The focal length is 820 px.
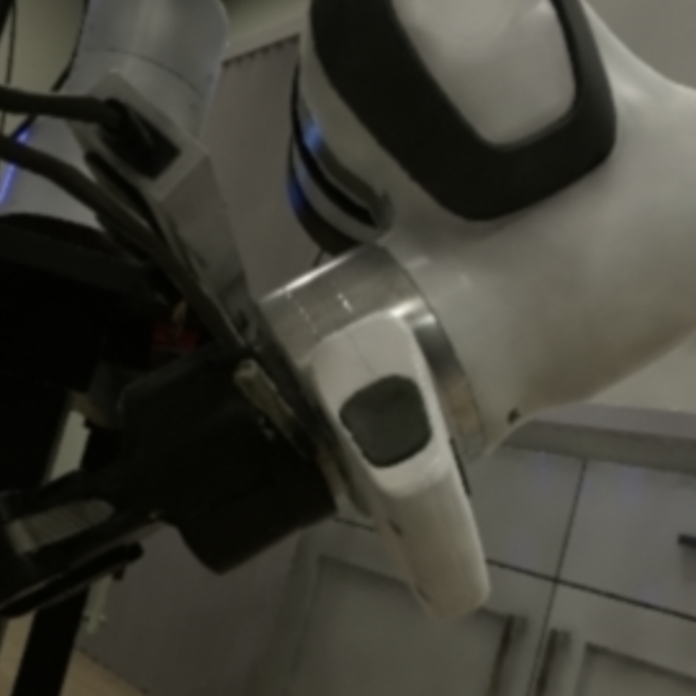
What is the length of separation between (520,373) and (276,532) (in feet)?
0.311

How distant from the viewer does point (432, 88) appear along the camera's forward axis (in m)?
0.253

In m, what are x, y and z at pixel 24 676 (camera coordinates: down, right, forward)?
(0.579, -0.569, 1.382)

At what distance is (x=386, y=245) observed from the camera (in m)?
0.277

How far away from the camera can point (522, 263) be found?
0.265 m

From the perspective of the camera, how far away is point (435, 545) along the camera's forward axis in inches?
8.62

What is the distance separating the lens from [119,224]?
0.609ft

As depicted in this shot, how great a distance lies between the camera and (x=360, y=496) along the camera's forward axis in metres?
0.263

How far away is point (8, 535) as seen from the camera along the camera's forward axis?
21.8cm

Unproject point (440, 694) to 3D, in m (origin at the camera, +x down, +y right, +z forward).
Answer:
(0.489, 0.130, 1.116)

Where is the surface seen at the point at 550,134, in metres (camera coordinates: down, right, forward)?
(-0.063, 0.061, 0.257)

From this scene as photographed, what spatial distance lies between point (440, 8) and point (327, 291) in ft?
0.297

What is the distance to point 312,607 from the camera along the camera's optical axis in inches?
52.59

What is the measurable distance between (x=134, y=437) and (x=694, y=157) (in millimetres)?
201

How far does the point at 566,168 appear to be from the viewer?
26.4 centimetres
